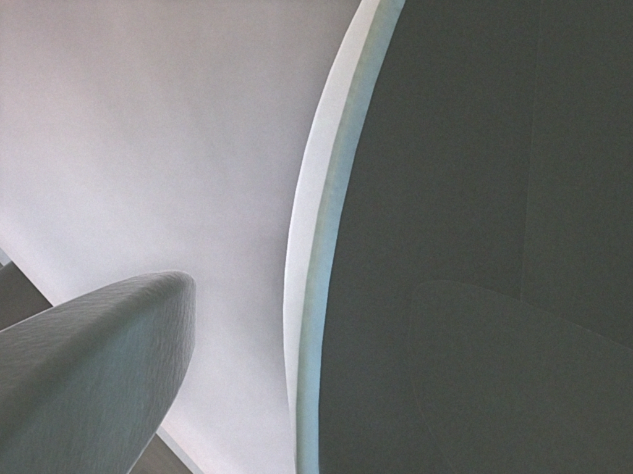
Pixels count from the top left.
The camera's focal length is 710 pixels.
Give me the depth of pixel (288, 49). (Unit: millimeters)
142 millimeters
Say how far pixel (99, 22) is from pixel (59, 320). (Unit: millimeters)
66 millimeters
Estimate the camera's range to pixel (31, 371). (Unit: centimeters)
6.5 centimeters
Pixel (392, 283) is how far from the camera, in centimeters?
14.3 centimeters
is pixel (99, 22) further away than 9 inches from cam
no
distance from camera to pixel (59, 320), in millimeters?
79 millimeters
